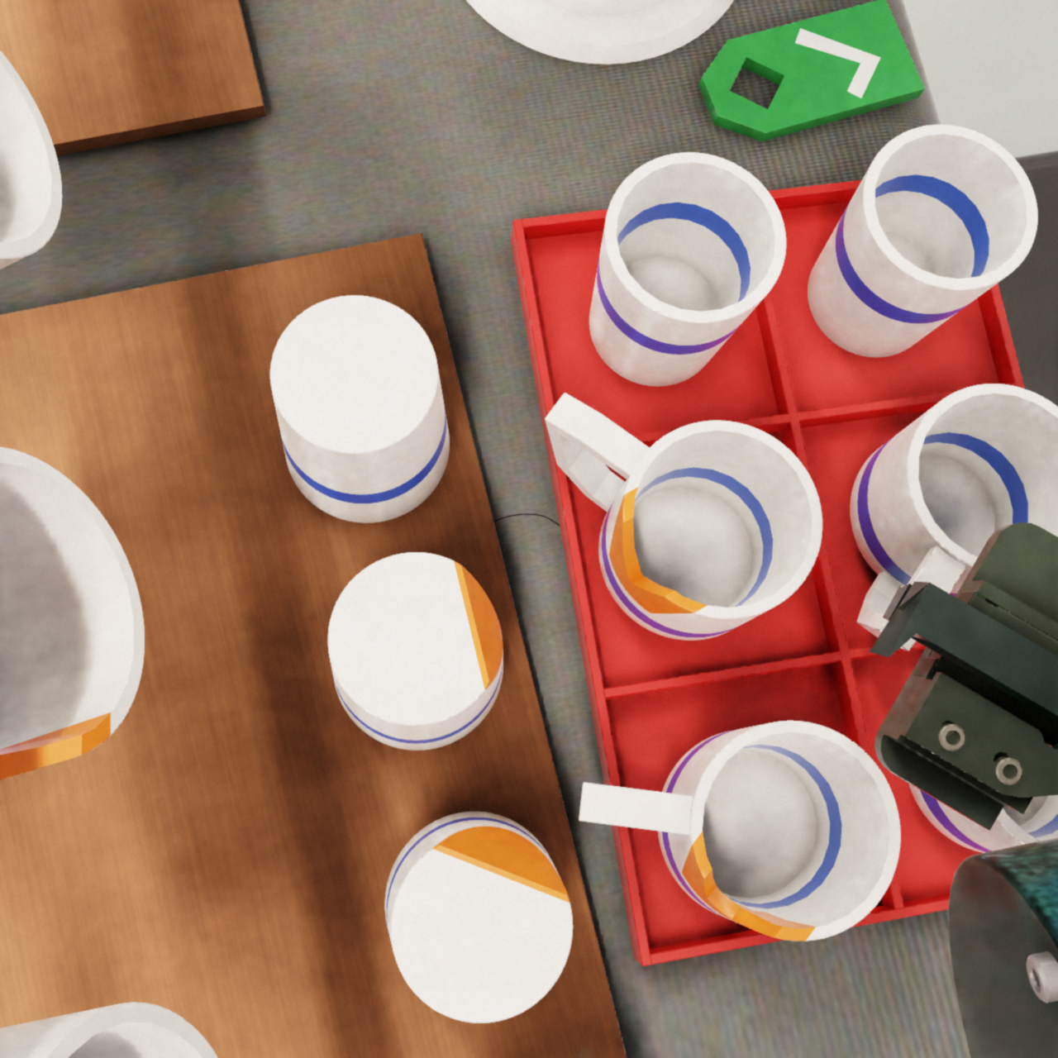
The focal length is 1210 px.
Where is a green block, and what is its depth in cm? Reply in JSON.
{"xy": [798, 55], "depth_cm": 42.8}
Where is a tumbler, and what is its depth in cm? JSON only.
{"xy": [475, 910], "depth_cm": 29.2}
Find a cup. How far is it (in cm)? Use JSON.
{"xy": [793, 826], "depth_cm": 36.6}
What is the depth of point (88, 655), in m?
0.23
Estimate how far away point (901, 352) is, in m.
0.41
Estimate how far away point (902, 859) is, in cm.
37.3
